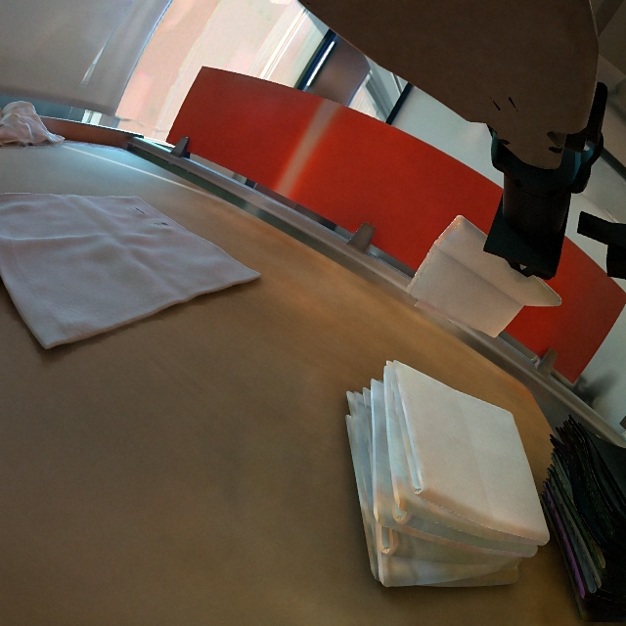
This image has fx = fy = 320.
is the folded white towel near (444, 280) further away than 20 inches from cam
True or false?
False.

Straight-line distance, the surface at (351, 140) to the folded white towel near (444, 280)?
21.1 inches.

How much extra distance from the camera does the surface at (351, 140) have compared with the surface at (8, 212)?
19.6 inches.

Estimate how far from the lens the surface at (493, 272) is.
13.1 inches.

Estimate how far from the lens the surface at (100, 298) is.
8.6 inches.

